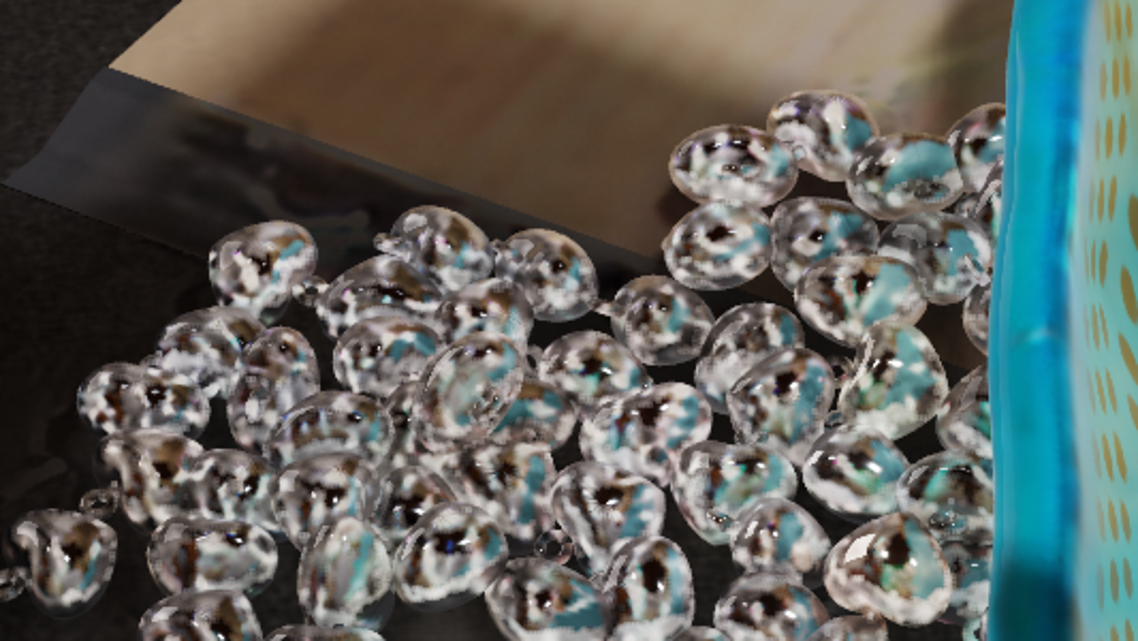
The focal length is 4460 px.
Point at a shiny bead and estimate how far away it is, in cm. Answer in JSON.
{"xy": [884, 172], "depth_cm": 62.7}
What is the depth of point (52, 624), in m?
0.586
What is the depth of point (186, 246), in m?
0.647
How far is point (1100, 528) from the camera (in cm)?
50.8
